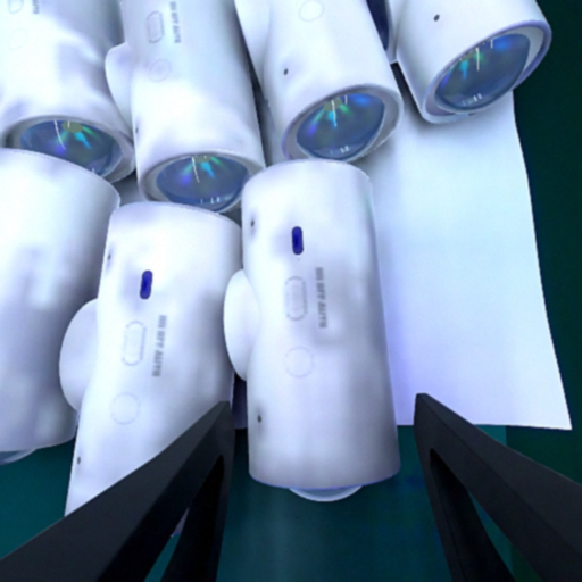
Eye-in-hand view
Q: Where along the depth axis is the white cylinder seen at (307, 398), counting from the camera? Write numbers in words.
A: One hundred four millimetres
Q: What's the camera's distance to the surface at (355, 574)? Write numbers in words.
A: One hundred thirty-eight millimetres
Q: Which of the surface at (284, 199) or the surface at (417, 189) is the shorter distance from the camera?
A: The surface at (284, 199)
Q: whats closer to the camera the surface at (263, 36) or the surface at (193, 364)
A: The surface at (193, 364)
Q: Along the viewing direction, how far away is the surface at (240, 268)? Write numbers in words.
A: One hundred thirty-six millimetres
